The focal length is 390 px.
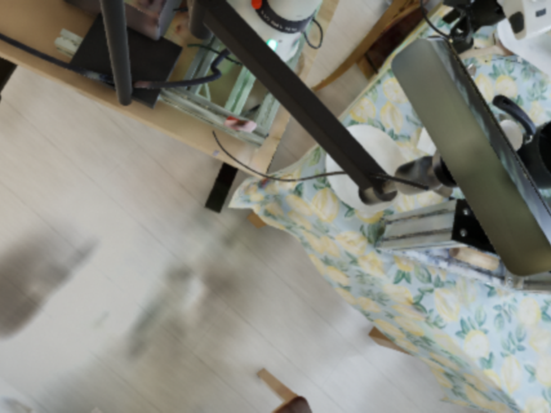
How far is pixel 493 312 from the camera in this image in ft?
3.408

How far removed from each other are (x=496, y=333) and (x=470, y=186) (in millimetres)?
952

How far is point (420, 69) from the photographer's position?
25.7 centimetres

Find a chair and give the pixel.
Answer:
[275,386]

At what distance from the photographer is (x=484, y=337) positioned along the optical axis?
1.018 meters

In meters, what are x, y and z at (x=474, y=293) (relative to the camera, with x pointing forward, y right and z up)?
(1.030, 0.512, -0.225)

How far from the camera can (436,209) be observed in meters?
0.782

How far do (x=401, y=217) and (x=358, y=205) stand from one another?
0.345ft

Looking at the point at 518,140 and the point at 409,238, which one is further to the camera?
the point at 518,140

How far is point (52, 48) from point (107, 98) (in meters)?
0.155

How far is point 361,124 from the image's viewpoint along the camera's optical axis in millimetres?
976

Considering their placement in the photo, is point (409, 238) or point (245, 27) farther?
point (409, 238)

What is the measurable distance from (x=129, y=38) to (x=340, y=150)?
27.35 inches

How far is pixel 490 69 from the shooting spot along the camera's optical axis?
1.179 meters

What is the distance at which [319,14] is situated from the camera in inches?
41.38

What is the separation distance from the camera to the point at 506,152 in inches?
10.04

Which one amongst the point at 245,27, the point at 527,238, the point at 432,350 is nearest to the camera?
the point at 527,238

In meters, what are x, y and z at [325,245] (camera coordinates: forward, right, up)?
(1.072, 0.136, -0.107)
